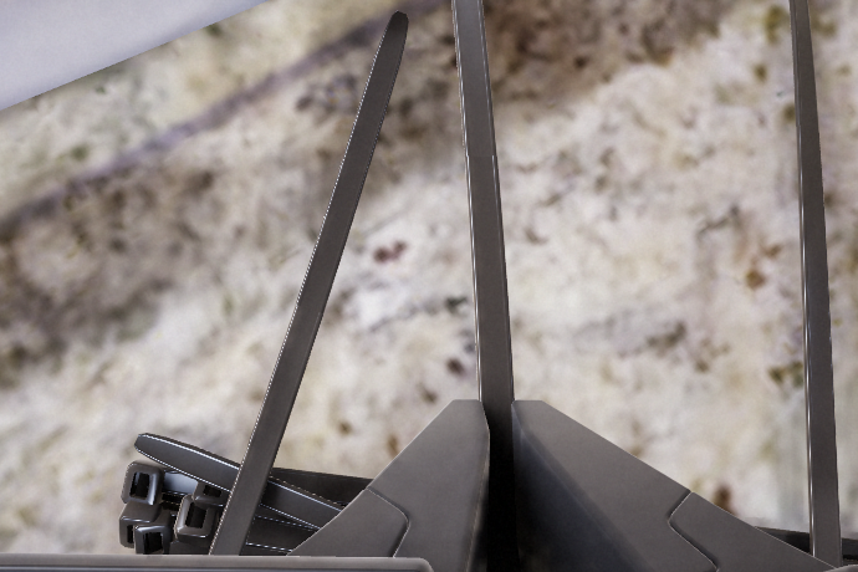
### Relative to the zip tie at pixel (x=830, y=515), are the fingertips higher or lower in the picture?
Higher.

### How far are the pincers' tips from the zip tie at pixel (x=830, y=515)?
Approx. 6.4 cm.

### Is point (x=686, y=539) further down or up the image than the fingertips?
Down.

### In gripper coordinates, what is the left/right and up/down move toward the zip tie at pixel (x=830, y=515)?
5.8 cm right; 2.2 cm down.

